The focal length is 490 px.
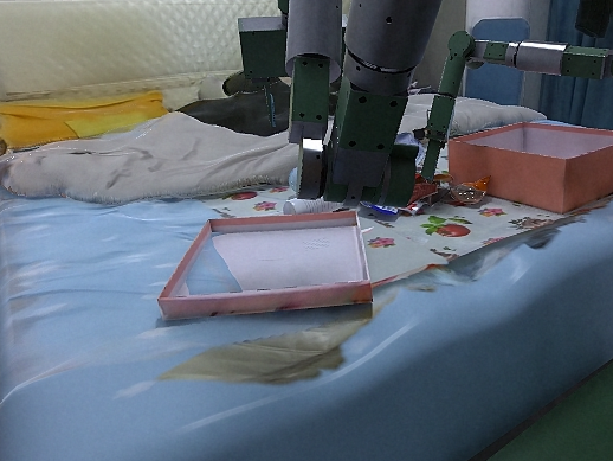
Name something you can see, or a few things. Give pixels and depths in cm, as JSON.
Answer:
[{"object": "coral cardboard box", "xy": [543, 180], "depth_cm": 95.0}, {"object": "grey quilt", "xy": [189, 152], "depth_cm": 142.6}, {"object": "orange snack packet", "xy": [462, 194], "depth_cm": 104.2}, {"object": "coral box lid", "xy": [295, 243], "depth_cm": 93.0}]

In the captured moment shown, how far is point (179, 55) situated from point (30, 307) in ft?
5.77

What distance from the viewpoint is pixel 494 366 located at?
0.72 metres

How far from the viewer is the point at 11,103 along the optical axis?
2035 mm

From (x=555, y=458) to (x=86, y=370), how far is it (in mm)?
651

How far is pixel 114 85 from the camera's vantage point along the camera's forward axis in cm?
217.8

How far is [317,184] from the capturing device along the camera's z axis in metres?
0.47

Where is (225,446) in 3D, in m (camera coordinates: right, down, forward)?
(-0.081, 0.220, 0.513)

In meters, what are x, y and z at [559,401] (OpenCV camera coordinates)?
(0.600, 0.404, 1.115)

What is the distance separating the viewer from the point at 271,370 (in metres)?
0.61

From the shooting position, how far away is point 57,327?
0.75 m

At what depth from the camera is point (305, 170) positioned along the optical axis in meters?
0.47

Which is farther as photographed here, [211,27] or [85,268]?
[211,27]

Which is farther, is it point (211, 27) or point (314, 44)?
point (211, 27)

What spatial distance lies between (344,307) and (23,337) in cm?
46.2

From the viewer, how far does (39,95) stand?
208.1 centimetres

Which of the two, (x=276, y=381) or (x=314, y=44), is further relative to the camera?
(x=276, y=381)

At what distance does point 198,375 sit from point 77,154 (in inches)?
39.71
